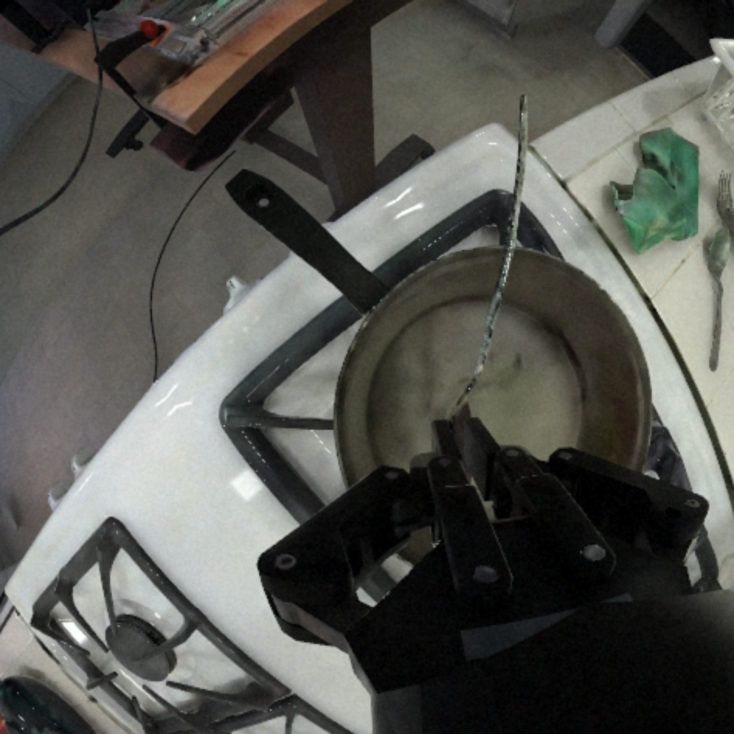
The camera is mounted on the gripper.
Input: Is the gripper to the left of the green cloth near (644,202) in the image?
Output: yes
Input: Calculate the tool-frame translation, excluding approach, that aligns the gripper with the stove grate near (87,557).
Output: 30.7 centimeters left, then 14.9 centimeters down
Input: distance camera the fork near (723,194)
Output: about 21.7 centimeters
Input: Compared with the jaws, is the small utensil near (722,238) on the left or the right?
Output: right
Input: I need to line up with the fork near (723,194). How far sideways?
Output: 30.4 centimeters right
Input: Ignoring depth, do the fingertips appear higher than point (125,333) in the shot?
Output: no
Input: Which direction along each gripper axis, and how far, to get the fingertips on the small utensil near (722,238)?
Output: 27.5 centimeters right, then 13.9 centimeters up, then 9.3 centimeters forward
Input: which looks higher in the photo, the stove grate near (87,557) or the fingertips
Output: the fingertips
